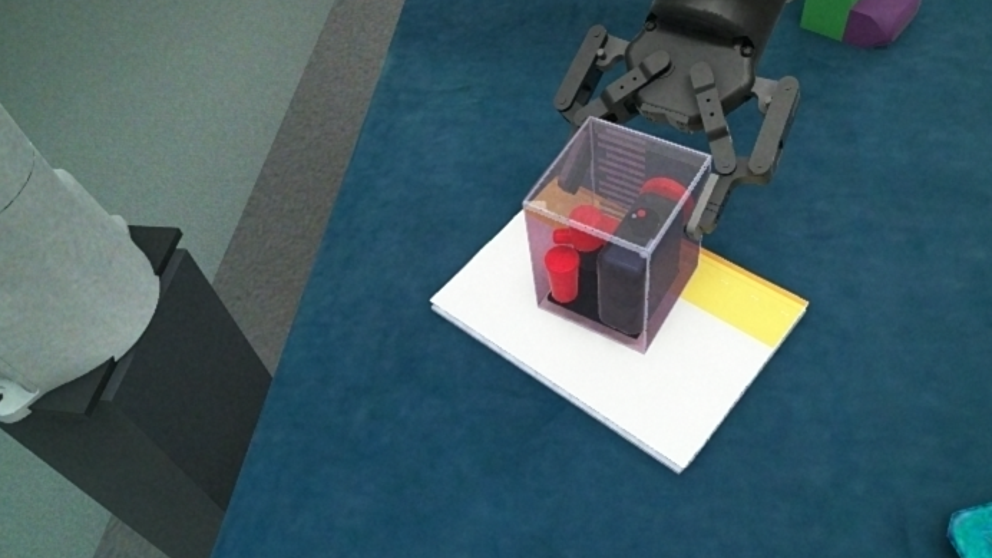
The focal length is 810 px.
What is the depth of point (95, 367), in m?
0.585
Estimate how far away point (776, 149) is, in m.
0.467
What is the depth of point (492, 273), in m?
0.589
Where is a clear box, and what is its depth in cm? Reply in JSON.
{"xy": [618, 273], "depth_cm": 46.7}
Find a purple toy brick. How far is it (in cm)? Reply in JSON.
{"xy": [885, 15], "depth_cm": 67.3}
